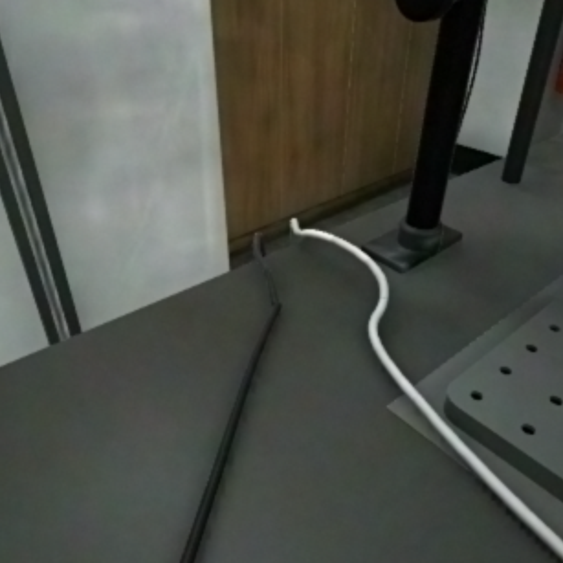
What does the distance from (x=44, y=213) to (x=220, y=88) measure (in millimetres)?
698

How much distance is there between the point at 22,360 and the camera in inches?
10.83

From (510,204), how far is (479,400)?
260 millimetres

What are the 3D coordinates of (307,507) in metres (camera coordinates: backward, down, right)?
(-0.204, 0.088, 0.010)

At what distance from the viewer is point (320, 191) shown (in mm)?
2014

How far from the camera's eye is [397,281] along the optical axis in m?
0.34

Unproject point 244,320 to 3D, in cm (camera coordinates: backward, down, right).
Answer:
(-30.3, 2.2, -2.1)

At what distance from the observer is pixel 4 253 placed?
3.462 feet

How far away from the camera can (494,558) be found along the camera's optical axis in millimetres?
187

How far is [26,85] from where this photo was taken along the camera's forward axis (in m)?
0.95

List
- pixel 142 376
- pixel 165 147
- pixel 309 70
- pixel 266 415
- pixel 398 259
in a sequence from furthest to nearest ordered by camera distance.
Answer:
pixel 309 70, pixel 165 147, pixel 398 259, pixel 142 376, pixel 266 415

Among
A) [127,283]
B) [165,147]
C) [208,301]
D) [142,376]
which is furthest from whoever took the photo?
[127,283]

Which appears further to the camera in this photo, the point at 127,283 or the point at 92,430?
the point at 127,283

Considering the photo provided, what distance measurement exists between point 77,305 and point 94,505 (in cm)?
108.6

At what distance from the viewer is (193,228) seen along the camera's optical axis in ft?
4.42

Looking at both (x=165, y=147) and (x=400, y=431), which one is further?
(x=165, y=147)

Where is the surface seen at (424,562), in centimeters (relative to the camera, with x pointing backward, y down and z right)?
(-18.6, 10.0, 5.1)

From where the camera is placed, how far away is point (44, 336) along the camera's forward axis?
3.921 feet

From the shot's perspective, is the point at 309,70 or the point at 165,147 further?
the point at 309,70

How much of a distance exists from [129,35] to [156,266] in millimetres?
537

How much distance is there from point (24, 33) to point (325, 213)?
1394mm

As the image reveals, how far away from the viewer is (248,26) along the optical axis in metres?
1.49

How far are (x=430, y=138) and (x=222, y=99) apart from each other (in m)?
1.33
